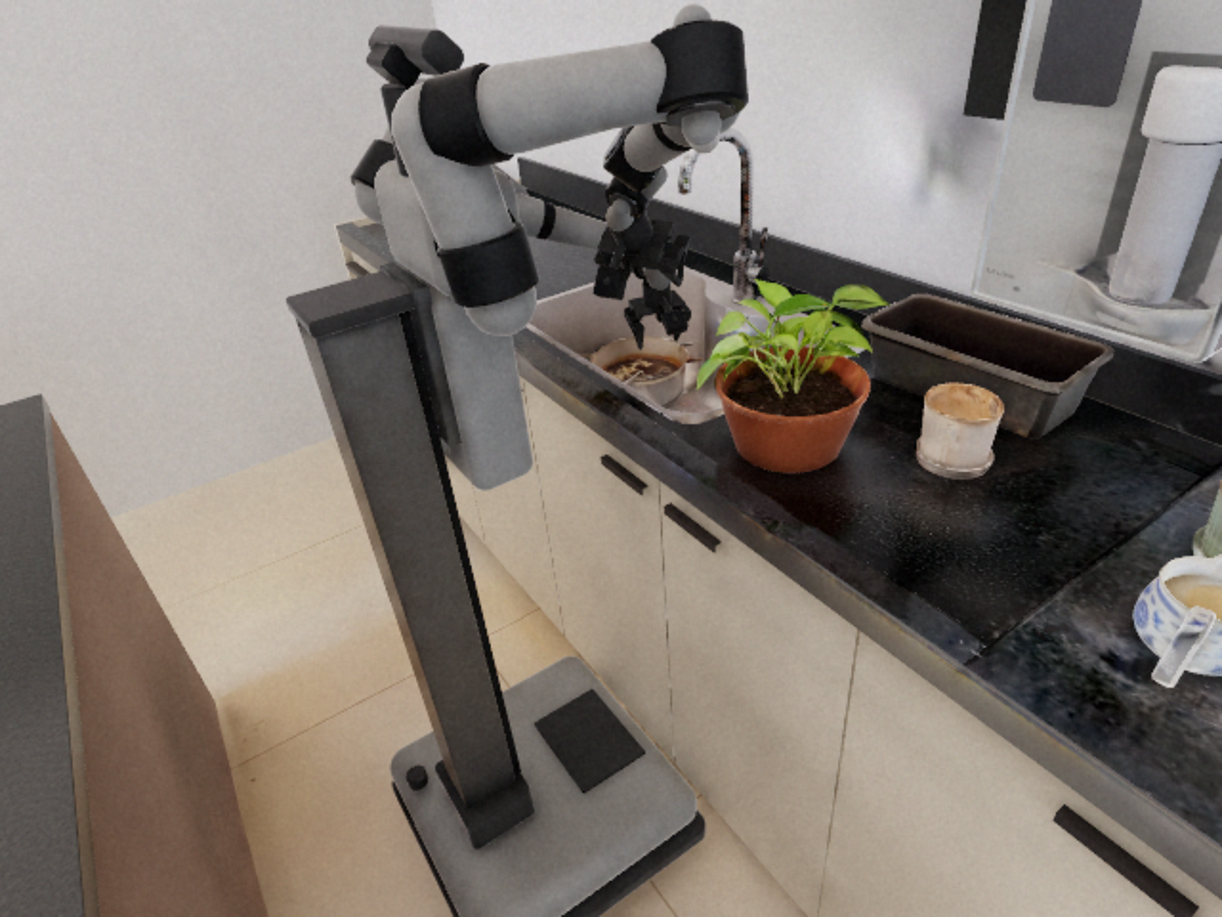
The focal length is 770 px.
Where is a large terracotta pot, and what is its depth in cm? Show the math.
Position in the image: (785, 430)
Edge pixels: (748, 460), (821, 300)
Size in pixels = sqrt((821 - 748)**2 + (460 - 300)**2) = 176 px
True size ~ 24.3 cm
Depth = focal length * true size / size in pixels = 770 * 24.3 / 176 = 106.3 cm
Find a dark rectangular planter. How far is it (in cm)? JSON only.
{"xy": [1024, 381], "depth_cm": 104.8}
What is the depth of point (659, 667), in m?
1.49
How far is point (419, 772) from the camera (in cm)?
150.9
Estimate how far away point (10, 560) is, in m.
1.06
